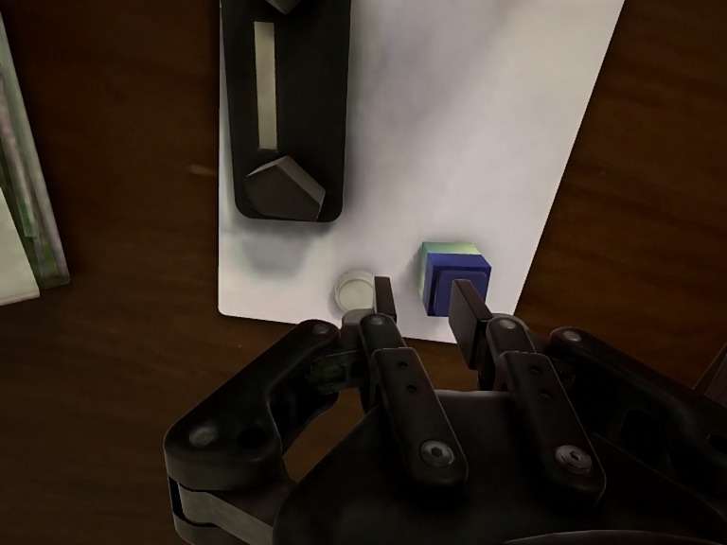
The in-plane displacement between the gripper axis and point (95, 108) amounts to 17.4 cm to the left and 7.7 cm up.
For the fingertips to be even with point (95, 108), the arm must advance 8.3 cm.
To land the fingertips on point (52, 480), translate the gripper 29.1 cm to the left, 21.7 cm down and 8.6 cm forward.
The lateral offset of point (135, 132) from the gripper fingertips is 15.4 cm to the left.
Looking through the camera, point (135, 132) is about 22.2 cm away.
Seen from the hand camera, aiming at point (135, 132) calls for a shift up.
